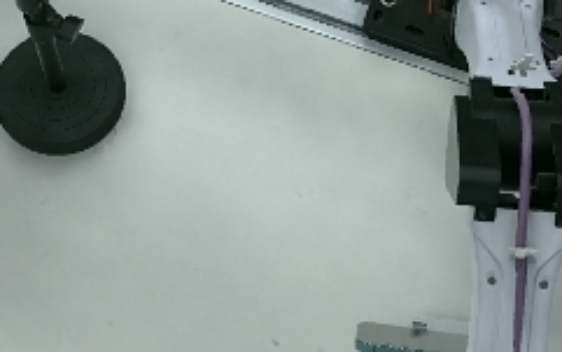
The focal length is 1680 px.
Q: Find the real distance, not the image one, between the surface at 190,192 and the black phone stand at 80,94. Answer in a sentence.
A: I get 13 centimeters.
Q: Need depth of the black phone stand at 80,94 from the camera. Tell me briefly.
A: 143 centimeters or so.
Q: Quick one: depth of the surface at 553,341? Answer in a sentence.
A: I'd say 137 centimeters.
Q: The surface at 341,138: less than 250 centimeters from camera? Reply YES or NO.
A: YES
Q: What's the camera depth reading for the surface at 544,341? Answer in a sentence.
A: It's roughly 105 centimeters from the lens.
Q: So how far away from us is the surface at 138,68 in this picture? Answer in a sentence.
A: I'd estimate 146 centimeters.
Q: How far away from the viewer does the surface at 276,187 sit? Answer in a sentence.
A: I'd say 142 centimeters.
Q: What's the camera depth reading for the surface at 329,82? Tell me briefly.
A: 146 centimeters or so.
